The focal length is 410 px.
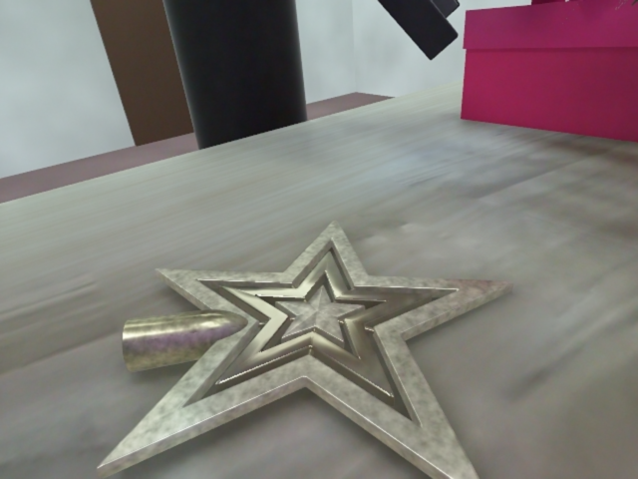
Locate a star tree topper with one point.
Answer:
[187, 418]

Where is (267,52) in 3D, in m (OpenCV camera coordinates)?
(-0.059, -0.213, 0.466)

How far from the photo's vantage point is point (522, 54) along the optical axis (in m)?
0.334

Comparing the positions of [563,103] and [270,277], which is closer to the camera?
[270,277]

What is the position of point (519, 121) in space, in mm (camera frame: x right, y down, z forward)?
(175, -103, 357)

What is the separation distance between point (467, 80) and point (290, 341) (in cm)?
33.5

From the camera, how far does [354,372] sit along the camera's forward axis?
12.5cm

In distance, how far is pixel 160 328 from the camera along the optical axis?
0.138 m

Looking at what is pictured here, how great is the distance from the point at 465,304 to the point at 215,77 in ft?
1.367

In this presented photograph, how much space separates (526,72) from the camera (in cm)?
33.7

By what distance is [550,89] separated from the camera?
0.328 m

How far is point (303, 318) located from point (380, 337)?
1.13 inches

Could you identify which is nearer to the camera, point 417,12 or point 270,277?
point 270,277

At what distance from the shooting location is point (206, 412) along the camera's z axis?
11.4cm

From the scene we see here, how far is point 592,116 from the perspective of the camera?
0.314 meters

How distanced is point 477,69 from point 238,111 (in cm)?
26.5

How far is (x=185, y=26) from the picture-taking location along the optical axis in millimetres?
452

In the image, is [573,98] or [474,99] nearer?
[573,98]
